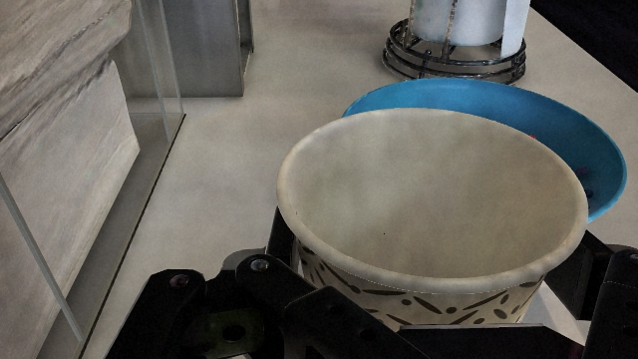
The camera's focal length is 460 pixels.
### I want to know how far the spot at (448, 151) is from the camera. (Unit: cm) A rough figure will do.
17 cm

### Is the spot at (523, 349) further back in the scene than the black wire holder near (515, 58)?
no

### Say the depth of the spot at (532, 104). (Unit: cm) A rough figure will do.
35 cm

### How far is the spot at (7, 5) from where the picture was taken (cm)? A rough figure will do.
20 cm

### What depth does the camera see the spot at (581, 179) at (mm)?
306 mm

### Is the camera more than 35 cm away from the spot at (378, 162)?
no

